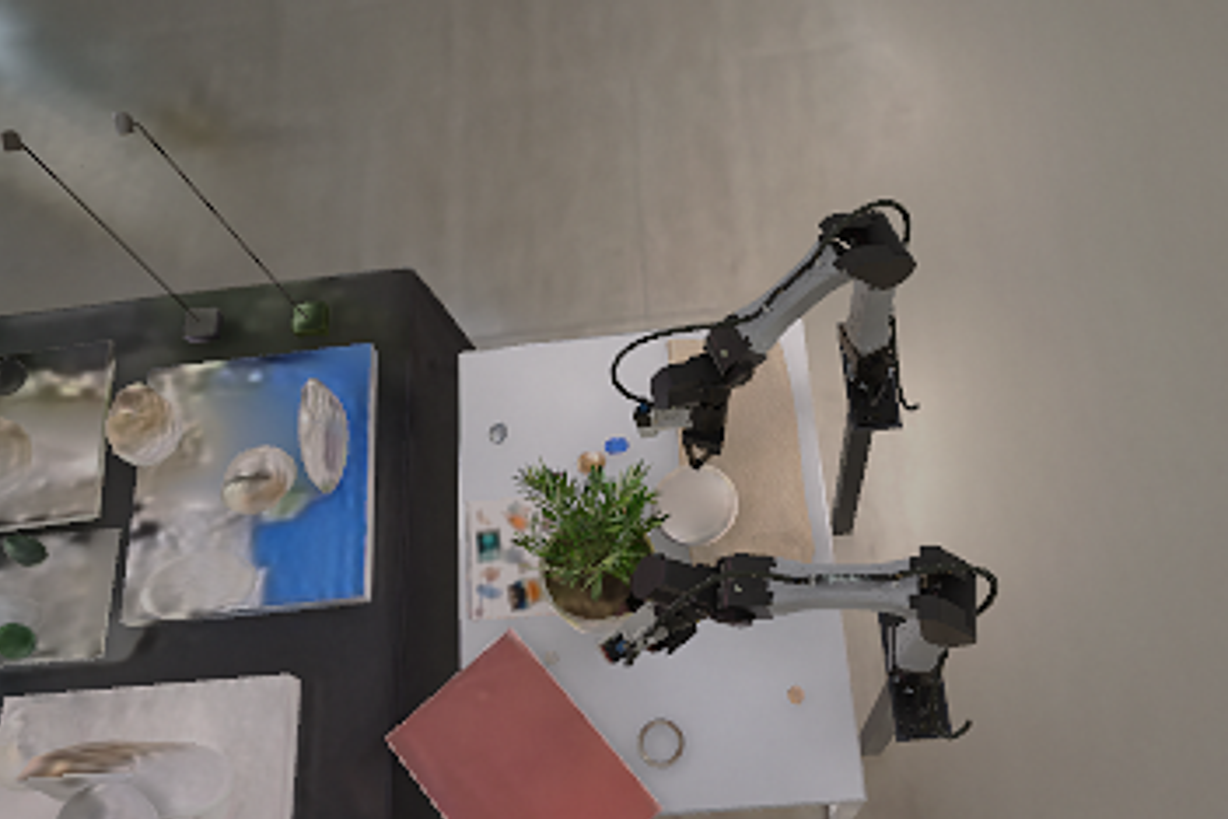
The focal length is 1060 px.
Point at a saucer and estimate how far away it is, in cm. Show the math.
Location: (711, 516)
Opposite edges: (694, 469), (694, 545)
Apparent size = 545 - 469 = 76 px
Actual size ≈ 12.8 cm
Distance = focal length * actual size / apparent size = 1060 * 12.8 / 76 = 178.5 cm
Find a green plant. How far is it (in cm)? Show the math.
Location: (607, 544)
Opposite edges: (591, 473), (591, 633)
Apparent size = 633 - 473 = 160 px
Actual size ≈ 23.8 cm
Distance = focal length * actual size / apparent size = 1060 * 23.8 / 160 = 157.7 cm
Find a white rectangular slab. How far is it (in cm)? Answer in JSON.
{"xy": [103, 789], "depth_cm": 154.8}
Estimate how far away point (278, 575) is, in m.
1.80
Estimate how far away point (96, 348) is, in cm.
202.3
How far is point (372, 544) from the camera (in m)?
1.84
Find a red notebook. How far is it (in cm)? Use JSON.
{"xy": [526, 740], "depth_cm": 164.6}
